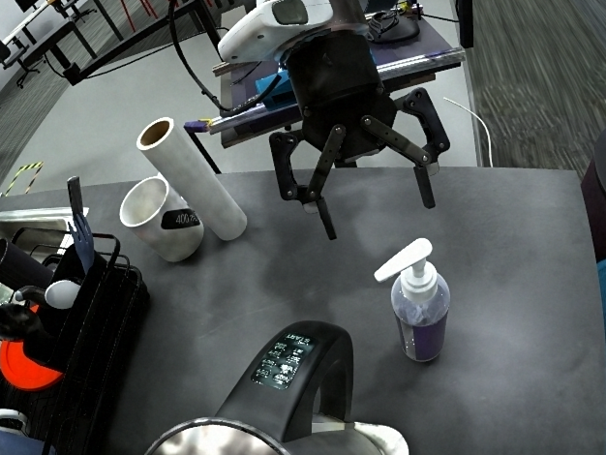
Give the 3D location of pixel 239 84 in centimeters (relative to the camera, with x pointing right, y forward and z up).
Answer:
(-16.6, 95.2, 37.2)

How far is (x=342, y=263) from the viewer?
0.489 meters

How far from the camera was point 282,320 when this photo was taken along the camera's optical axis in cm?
47.0

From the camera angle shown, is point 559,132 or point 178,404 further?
point 559,132

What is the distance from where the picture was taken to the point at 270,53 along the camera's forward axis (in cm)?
30.3

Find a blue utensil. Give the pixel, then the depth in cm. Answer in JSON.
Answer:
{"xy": [83, 249], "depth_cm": 38.8}

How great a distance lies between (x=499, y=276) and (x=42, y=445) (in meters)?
0.629

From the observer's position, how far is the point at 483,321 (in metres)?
0.393

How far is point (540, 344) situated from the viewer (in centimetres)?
35.7

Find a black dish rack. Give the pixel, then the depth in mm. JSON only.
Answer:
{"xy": [45, 449], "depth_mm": 323}

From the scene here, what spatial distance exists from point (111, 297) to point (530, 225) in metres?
0.549

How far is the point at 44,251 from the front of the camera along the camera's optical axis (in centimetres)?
90.6

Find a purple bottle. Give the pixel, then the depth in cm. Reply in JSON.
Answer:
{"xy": [418, 319], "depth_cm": 27.8}

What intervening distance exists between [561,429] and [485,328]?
0.146 metres

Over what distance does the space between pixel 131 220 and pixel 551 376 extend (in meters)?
0.585

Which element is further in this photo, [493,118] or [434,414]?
[493,118]

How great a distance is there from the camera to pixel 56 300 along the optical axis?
365 millimetres

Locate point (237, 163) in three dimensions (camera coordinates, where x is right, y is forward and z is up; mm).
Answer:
(-339, 1970, 334)

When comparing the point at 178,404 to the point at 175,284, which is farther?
the point at 175,284

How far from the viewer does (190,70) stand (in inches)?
17.07
